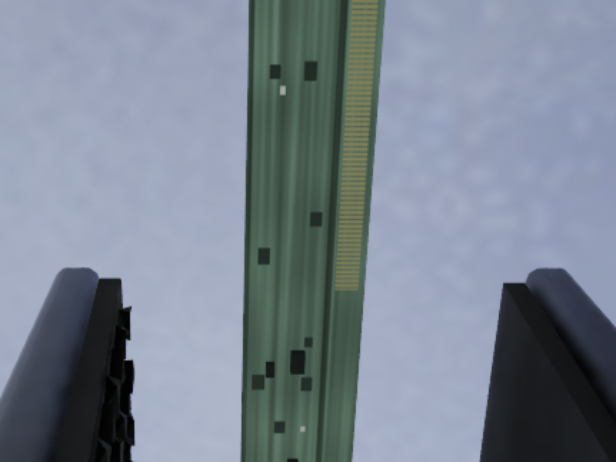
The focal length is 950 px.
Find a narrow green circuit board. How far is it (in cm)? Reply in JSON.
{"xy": [310, 389], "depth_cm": 10.1}
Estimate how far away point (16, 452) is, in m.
0.063
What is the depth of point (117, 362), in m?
0.080
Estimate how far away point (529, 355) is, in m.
0.081
